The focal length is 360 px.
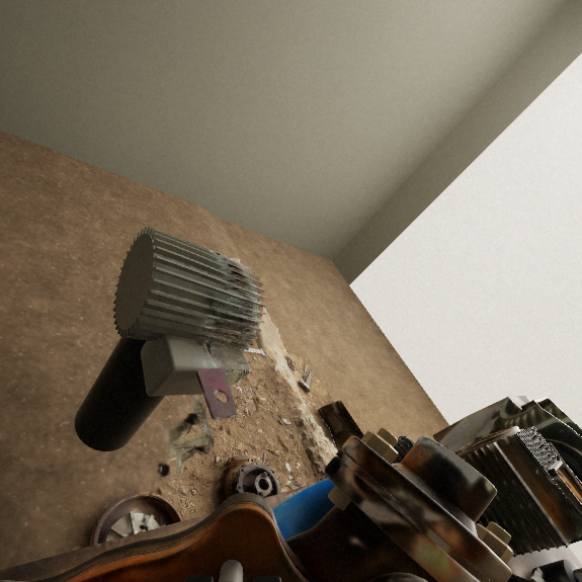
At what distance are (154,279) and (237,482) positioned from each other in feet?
2.760

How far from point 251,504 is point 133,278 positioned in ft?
2.506

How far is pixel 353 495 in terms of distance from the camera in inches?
5.20

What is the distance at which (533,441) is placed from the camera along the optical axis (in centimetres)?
52.5

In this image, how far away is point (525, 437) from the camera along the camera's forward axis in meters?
0.514

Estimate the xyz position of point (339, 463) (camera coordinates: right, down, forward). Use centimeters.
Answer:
(1.9, 6.9, 14.1)

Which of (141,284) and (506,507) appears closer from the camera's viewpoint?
(506,507)

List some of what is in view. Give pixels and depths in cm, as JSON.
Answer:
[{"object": "big motor", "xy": [163, 288], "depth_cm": 71.1}]

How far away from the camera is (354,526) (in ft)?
0.430

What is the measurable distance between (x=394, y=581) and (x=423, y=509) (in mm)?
27

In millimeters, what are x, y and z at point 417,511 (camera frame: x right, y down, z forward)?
(43, 78, 124)

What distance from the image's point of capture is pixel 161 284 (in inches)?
27.91

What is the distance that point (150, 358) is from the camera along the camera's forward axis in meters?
0.772

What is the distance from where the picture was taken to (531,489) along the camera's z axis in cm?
46.9

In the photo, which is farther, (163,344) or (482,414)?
(163,344)

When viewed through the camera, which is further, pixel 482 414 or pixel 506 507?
pixel 482 414

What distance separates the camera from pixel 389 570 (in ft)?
0.397

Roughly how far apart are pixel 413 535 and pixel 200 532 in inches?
2.89
